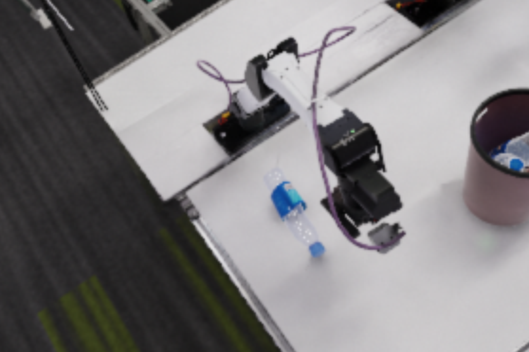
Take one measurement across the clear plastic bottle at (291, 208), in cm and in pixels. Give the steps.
True size: about 21.2 cm
Endpoints: (272, 168), (312, 249)
Size in the image = sqrt((312 - 272)^2 + (249 - 168)^2) = 90 px
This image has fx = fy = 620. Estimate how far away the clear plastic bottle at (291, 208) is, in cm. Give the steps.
Depth = focal length * true size / size in the image = 620 * 21.2 / 90 = 146.0 cm
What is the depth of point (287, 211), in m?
1.395
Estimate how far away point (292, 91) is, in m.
1.063
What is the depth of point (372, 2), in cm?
169.2
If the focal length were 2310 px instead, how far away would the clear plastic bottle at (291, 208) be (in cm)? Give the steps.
Depth = focal length * true size / size in the image = 2310 * 21.2 / 90 = 544.1 cm
